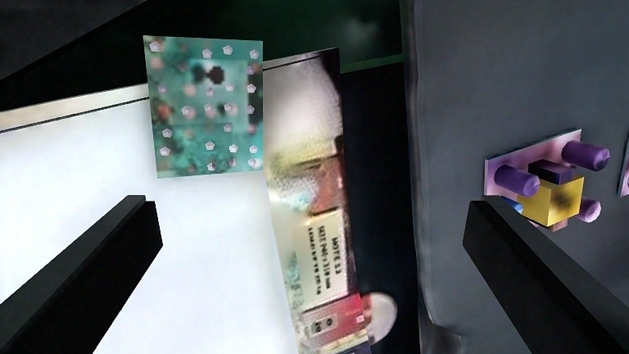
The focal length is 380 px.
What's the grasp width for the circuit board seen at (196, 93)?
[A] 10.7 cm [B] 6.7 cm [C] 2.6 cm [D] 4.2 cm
D
